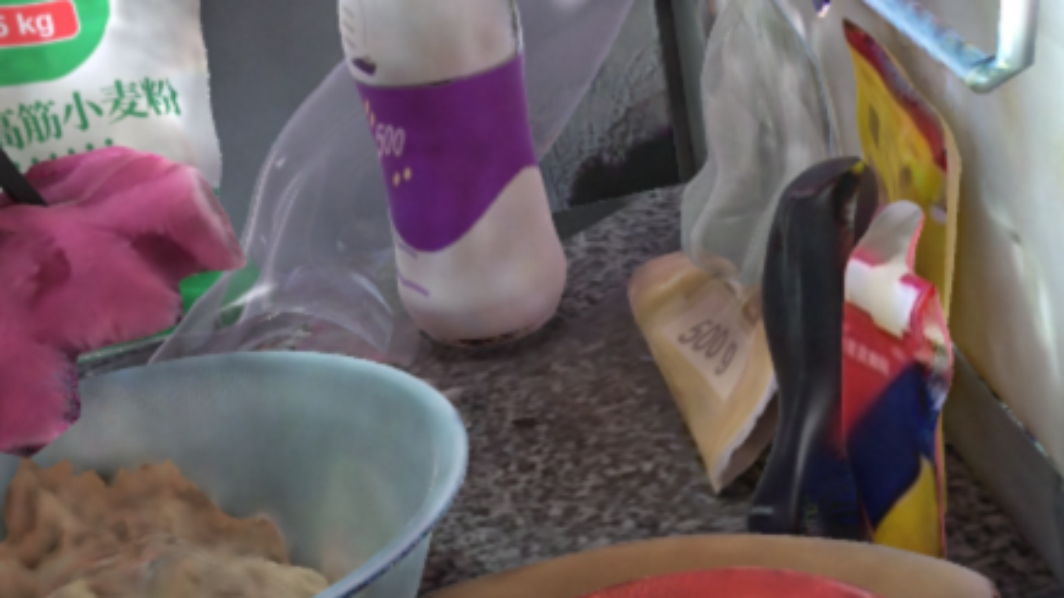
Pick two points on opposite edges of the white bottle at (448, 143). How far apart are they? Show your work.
Physical size ≈ 8.7 cm
Endpoints: (378, 157), (531, 127)
Size in pixels = √((531 − 378)² + (157 − 127)²) = 156 px
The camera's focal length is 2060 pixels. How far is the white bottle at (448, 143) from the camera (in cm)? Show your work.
Distance = focal length × physical size ÷ size in pixels = 2060 × 8.7 ÷ 156 = 114.9 cm
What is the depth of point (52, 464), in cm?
96.4
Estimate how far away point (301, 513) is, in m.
0.974
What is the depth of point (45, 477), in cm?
96.2
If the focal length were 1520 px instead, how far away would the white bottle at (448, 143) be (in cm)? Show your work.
Distance = focal length × physical size ÷ size in pixels = 1520 × 8.7 ÷ 156 = 84.8 cm
